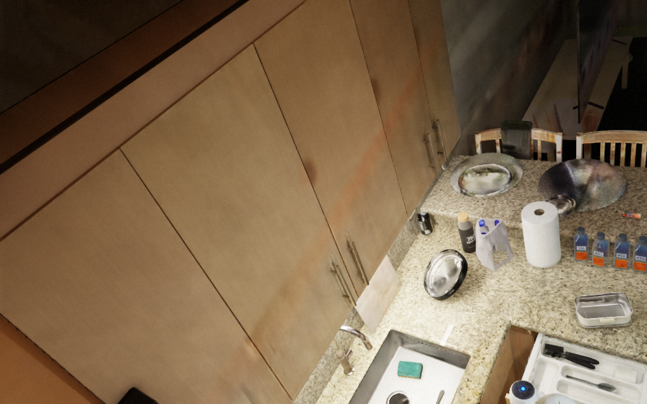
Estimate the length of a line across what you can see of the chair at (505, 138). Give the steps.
Real size ≈ 46.2 cm
Opposite edges: (474, 136), (562, 142)
Size in pixels = √((562 - 474)² + (142 - 136)²) = 88 px
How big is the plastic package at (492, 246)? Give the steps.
Real size ≈ 24.2 cm
Opposite edges: (484, 218), (498, 268)
Size in pixels = √((498 - 484)² + (268 - 218)²) = 52 px
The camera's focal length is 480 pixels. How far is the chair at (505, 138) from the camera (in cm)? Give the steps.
Distance = focal length × real size / size in pixels = 480 × 46.2 / 88 = 252.0 cm
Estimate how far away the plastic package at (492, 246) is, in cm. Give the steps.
Distance = focal length × real size / size in pixels = 480 × 24.2 / 52 = 223.4 cm
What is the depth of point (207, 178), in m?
1.043
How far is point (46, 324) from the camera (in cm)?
81.2
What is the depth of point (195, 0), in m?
1.318
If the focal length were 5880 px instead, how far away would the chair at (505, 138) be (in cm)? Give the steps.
Distance = focal length × real size / size in pixels = 5880 × 46.2 / 88 = 3087.0 cm
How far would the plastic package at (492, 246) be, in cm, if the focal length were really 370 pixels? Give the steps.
Distance = focal length × real size / size in pixels = 370 × 24.2 / 52 = 172.2 cm
